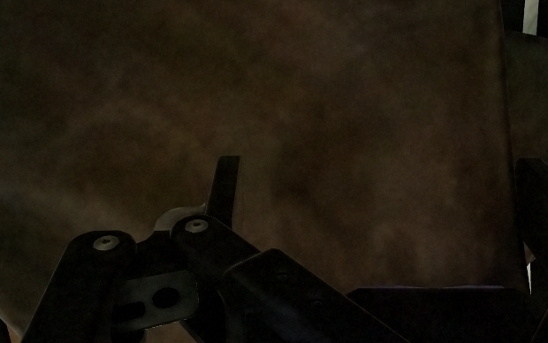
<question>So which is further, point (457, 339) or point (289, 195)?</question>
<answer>point (289, 195)</answer>
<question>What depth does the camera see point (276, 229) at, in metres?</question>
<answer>0.172</answer>
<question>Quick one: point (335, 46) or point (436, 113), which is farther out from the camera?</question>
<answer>point (335, 46)</answer>
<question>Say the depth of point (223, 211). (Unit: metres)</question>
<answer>0.127</answer>
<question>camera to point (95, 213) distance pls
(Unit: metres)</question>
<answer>0.188</answer>
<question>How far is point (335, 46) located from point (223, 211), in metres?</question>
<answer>0.072</answer>
